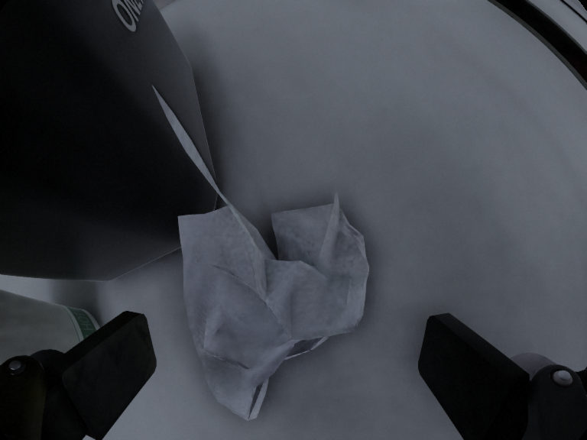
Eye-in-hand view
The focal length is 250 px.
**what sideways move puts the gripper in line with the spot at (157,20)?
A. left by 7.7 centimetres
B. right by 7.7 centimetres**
A.

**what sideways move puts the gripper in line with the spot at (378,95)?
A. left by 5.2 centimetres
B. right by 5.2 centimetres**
B.

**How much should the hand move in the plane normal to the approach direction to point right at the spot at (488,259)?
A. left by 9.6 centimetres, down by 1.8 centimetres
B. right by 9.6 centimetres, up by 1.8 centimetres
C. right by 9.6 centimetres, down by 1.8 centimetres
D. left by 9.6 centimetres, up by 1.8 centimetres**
B.

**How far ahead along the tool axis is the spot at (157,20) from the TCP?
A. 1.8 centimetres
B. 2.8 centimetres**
B.

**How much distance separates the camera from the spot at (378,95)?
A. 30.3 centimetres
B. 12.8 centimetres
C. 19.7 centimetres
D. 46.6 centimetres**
B.

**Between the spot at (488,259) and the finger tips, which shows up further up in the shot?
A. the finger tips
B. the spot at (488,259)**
B.

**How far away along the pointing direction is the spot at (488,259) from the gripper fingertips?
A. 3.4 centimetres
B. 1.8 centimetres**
B.

